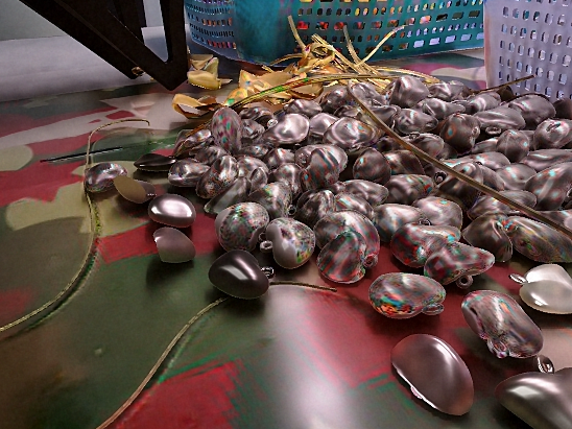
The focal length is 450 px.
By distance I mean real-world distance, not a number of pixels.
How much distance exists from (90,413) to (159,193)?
0.087 metres

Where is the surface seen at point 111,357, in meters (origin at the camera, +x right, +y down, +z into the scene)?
(-0.036, 0.029, 0.088)

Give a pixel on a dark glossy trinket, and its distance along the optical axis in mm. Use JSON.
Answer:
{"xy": [231, 265], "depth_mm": 101}

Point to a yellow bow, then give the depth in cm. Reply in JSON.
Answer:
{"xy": [212, 67], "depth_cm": 27.2}

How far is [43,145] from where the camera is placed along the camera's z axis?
0.191 m

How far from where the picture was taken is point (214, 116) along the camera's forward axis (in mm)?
155

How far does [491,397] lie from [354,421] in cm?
2.6

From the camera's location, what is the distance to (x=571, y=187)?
5.26 inches

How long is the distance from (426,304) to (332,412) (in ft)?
0.103

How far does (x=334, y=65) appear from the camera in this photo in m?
0.271

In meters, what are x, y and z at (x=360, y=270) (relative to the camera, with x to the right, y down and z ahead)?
(0.018, 0.014, 0.111)

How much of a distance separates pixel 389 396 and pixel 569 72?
17.3cm

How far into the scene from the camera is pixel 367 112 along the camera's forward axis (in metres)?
0.151

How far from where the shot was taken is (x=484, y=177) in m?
0.137

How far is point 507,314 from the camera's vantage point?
9.1cm

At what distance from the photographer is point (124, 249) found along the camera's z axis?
4.80 inches

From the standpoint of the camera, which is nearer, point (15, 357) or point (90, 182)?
point (15, 357)

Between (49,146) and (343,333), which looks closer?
(343,333)

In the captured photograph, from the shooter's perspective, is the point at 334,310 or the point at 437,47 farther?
the point at 437,47
